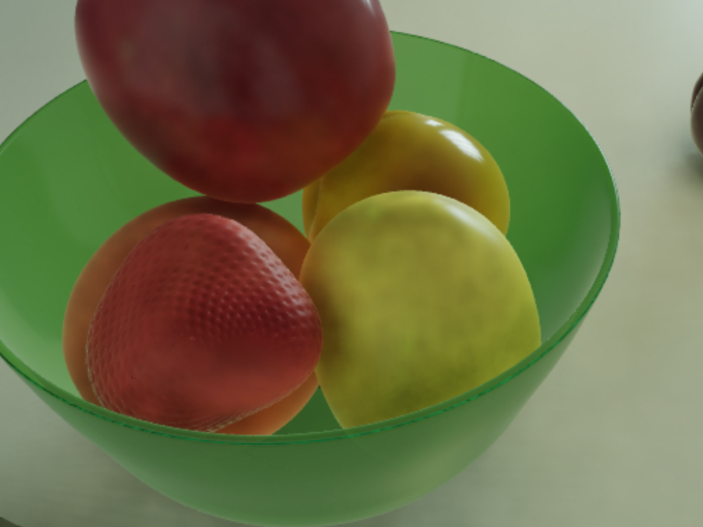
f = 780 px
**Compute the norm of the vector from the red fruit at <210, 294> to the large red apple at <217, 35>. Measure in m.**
I'd say 0.061 m.

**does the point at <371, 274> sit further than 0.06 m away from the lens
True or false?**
True

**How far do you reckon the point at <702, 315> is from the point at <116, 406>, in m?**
Roughly 0.206 m in a straight line.

